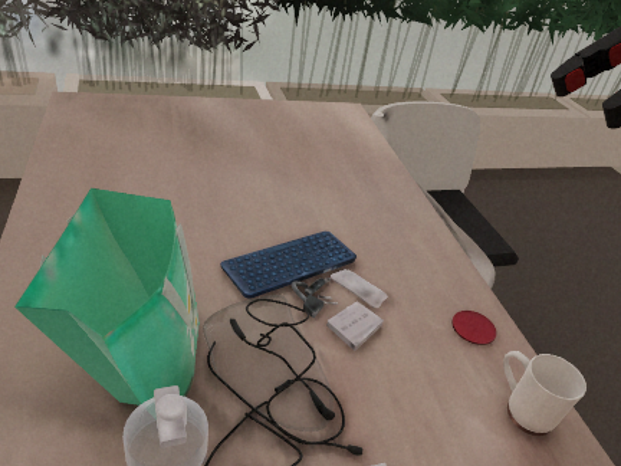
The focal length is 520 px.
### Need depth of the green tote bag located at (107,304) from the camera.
about 0.78 m

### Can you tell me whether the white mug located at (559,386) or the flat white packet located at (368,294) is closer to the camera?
the white mug

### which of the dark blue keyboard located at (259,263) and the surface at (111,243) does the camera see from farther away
the dark blue keyboard located at (259,263)

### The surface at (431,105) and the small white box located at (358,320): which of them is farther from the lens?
the surface at (431,105)

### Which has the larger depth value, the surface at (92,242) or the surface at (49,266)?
the surface at (92,242)

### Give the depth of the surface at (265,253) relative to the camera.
about 1.09 m

